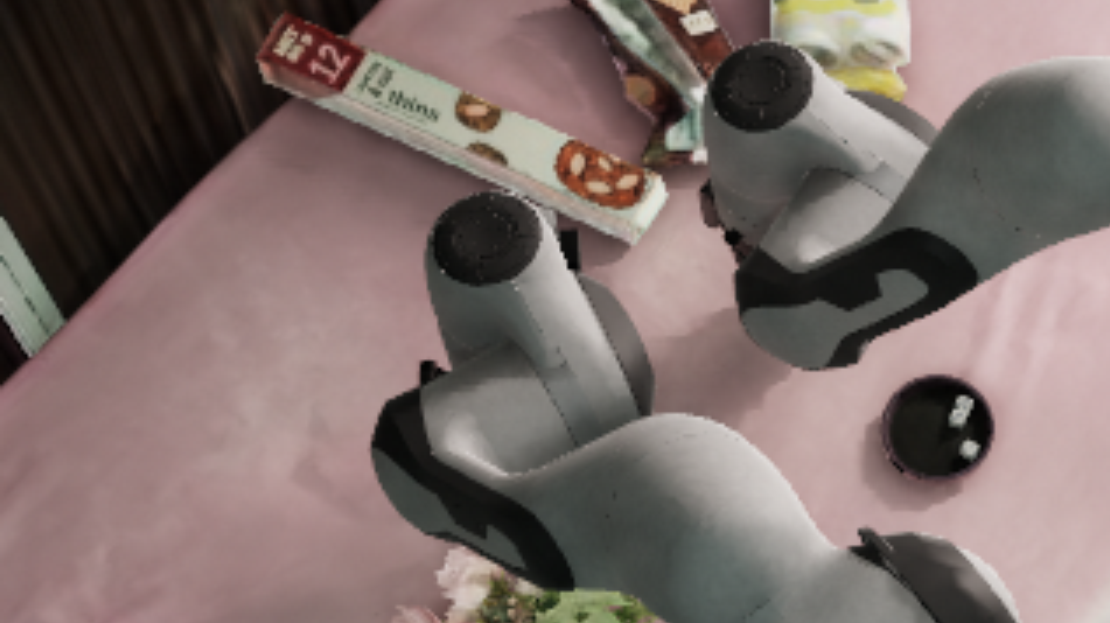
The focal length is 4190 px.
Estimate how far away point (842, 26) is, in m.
3.157
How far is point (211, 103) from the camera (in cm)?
323.0
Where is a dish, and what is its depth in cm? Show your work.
Pixel: (922, 460)
Endpoints: (882, 430), (993, 430)
Span in pixels = 993 - 882 = 111 px
Real span ≈ 8.2 cm
Distance from the camera = focal length · real span / span in pixels = 4190 · 8.2 / 111 = 309.5 cm
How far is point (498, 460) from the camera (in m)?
2.593
